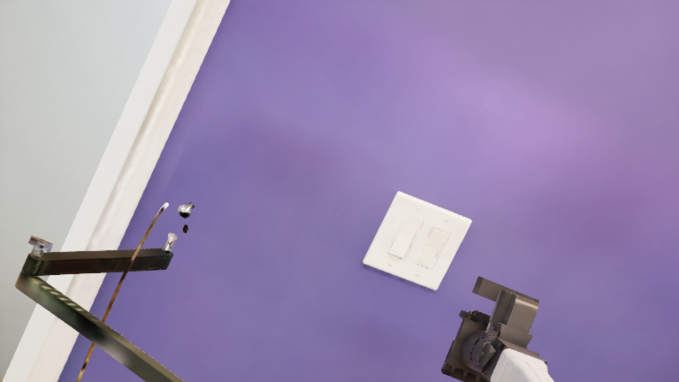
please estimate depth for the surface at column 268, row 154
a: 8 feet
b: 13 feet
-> b
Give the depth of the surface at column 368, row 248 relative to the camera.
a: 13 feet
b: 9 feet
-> a
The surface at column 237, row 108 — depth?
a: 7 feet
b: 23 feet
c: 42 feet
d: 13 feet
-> d
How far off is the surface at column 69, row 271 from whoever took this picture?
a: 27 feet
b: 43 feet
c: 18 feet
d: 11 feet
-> d
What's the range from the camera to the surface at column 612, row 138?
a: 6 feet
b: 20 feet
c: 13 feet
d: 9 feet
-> c
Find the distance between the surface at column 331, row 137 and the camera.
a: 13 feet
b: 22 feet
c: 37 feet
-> a
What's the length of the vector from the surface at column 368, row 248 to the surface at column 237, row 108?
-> 1 foot
